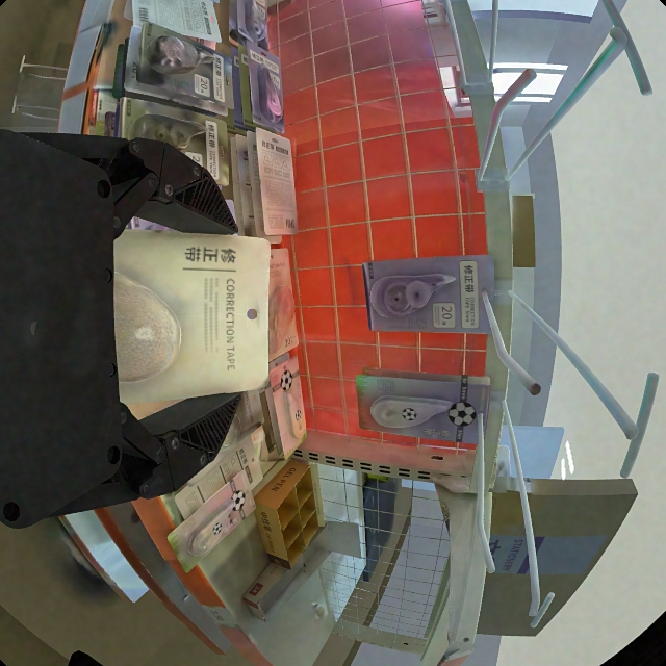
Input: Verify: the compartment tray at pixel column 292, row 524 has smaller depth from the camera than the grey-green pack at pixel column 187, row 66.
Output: no
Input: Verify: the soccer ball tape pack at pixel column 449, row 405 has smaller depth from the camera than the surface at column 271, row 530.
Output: yes
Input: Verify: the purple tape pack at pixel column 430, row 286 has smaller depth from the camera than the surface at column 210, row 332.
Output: no
